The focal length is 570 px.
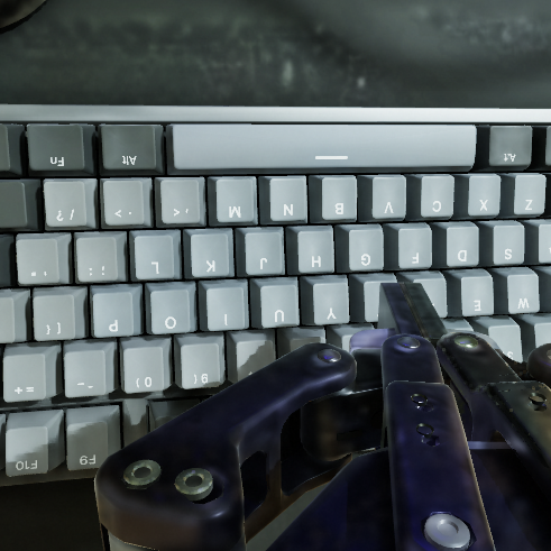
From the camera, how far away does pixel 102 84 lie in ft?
0.721

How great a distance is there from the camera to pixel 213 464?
9.0 cm

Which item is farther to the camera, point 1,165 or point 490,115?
point 490,115

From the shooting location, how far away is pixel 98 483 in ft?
0.288

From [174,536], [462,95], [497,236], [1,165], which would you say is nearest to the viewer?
[174,536]

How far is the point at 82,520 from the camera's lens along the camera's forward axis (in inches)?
9.07

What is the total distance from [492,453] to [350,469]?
0.079ft

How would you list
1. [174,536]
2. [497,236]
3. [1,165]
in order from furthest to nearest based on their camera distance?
[497,236], [1,165], [174,536]

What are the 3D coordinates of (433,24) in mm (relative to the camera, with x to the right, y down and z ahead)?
(68, -107, 240)

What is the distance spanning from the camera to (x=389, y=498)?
86 millimetres

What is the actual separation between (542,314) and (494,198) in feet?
0.173

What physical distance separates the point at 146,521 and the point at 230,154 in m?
0.141

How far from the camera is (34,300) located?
0.190 meters

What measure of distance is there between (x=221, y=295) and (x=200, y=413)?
10.0 cm

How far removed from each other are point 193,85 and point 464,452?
18.3 cm

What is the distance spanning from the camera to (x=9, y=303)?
0.189 meters

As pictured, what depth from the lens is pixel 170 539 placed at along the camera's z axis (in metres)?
0.083

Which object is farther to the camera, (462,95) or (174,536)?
(462,95)

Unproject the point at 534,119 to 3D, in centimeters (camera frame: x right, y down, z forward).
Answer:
(10.6, -6.4, 22.9)

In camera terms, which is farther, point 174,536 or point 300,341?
point 300,341

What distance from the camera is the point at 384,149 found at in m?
0.209

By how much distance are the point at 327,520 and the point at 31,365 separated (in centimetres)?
13.8

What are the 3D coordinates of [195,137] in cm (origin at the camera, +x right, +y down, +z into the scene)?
(-2.8, -4.8, 19.7)
